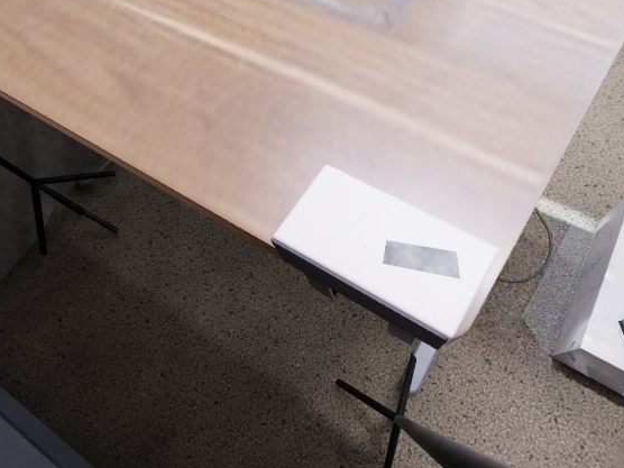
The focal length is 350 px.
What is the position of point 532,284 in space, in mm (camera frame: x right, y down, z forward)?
(740, 185, 1066)

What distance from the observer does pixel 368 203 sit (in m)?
0.257

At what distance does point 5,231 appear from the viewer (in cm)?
140.5

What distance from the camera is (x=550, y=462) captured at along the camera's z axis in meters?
0.817

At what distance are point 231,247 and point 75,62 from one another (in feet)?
3.019

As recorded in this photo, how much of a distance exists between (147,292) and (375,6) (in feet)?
3.916

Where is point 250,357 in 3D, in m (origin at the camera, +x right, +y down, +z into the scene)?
(-0.184, 0.430, 1.126)

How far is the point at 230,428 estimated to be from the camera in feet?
3.383

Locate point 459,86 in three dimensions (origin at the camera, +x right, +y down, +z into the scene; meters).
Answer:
(0.145, -0.128, 0.346)

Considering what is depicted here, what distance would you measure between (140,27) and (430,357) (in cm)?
97.5

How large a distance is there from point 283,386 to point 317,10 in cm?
97.2

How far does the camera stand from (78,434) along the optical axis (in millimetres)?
1111

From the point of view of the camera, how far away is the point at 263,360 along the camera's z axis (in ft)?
3.651

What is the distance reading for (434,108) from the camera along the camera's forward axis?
339 mm

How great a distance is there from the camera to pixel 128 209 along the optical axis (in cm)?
149.5

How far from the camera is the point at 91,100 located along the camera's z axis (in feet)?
1.371
